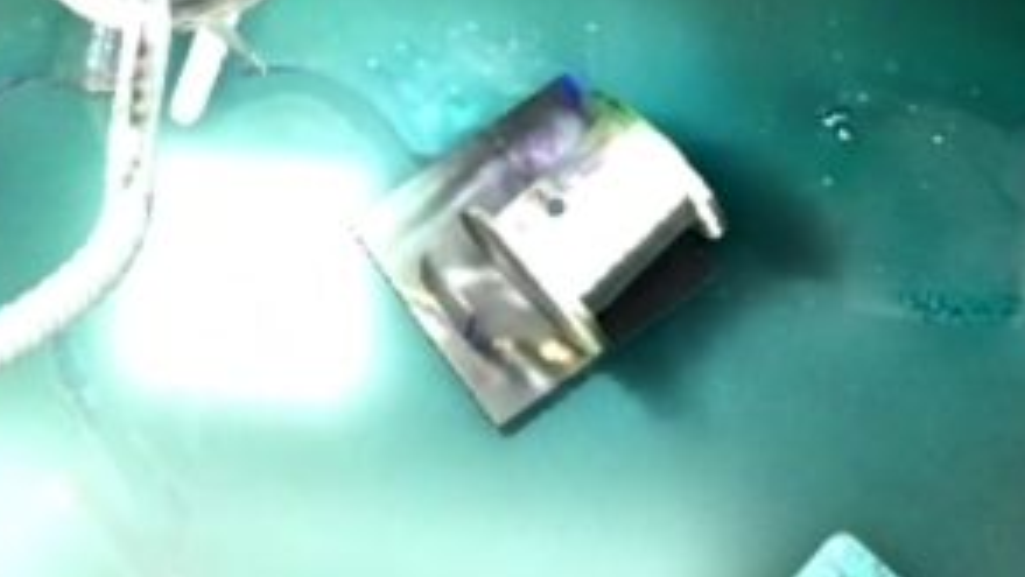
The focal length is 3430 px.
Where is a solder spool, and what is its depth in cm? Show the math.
Position in the image: (561, 271)
Edge pixels: (474, 133), (622, 340)
Span in pixels = sqrt((622 - 474)^2 + (340 - 133)^2) = 254 px
Real span: about 8.0 cm
Depth = focal length * real span / span in pixels = 3430 * 8.0 / 254 = 108.0 cm
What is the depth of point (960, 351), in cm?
109.3
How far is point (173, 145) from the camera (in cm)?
106.5
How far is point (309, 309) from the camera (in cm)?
106.0
